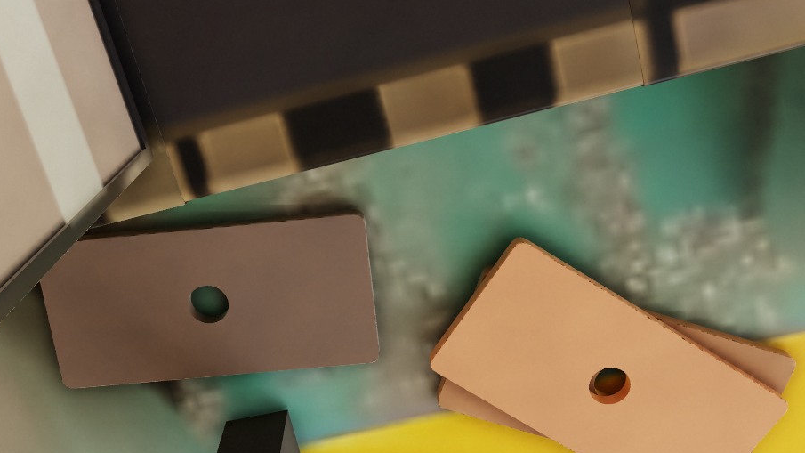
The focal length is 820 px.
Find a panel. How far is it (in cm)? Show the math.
Pixel: (549, 324)
Opposite edges: (568, 448), (650, 314)
Span in the image = sqrt((650 - 568)^2 + (448 - 314)^2) = 157 px
Physical span: about 10.2 cm
Depth = focal length * physical span / span in the image = 820 * 10.2 / 157 = 53.3 cm
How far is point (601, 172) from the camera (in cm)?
48.8
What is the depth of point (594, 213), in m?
0.494
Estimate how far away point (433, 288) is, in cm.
51.0
